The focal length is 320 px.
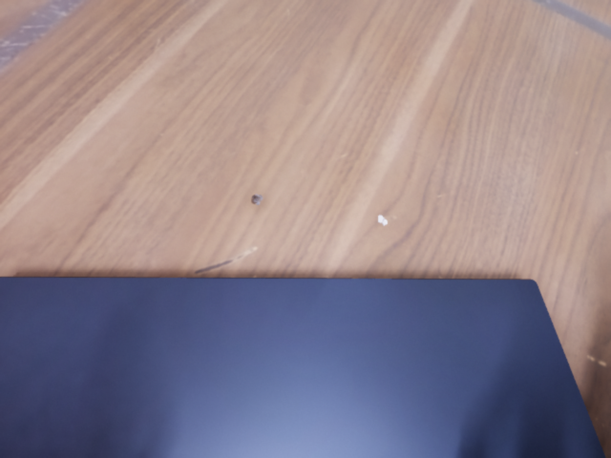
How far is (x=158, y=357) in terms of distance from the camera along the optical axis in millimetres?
150

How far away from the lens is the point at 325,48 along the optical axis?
25.6 cm

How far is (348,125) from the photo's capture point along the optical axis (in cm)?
23.5

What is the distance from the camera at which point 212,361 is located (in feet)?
0.500

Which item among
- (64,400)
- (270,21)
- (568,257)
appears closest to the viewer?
(64,400)

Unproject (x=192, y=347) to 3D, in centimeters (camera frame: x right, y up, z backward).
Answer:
(-5.4, -5.7, -15.4)

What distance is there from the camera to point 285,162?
217 millimetres

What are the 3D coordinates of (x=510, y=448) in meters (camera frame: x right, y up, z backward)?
(0.097, -0.104, -0.152)

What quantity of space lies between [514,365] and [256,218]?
16.5 cm

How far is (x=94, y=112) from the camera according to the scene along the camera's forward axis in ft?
0.686

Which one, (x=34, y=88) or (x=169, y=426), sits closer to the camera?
(x=169, y=426)

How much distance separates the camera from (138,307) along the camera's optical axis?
0.159 m

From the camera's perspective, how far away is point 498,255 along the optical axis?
0.713ft

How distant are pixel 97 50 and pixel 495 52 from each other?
31.8cm

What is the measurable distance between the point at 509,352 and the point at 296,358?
116mm

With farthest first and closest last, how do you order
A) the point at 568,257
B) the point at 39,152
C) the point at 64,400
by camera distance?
the point at 568,257, the point at 39,152, the point at 64,400

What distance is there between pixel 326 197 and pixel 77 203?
150 millimetres

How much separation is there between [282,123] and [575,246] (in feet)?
0.739

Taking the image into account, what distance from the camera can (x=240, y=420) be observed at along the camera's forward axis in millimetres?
143

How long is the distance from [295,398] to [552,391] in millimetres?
135

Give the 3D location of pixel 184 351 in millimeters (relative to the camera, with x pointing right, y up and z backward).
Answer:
(-57, -58, -153)

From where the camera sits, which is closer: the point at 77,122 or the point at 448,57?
the point at 77,122

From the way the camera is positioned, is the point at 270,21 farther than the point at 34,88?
Yes
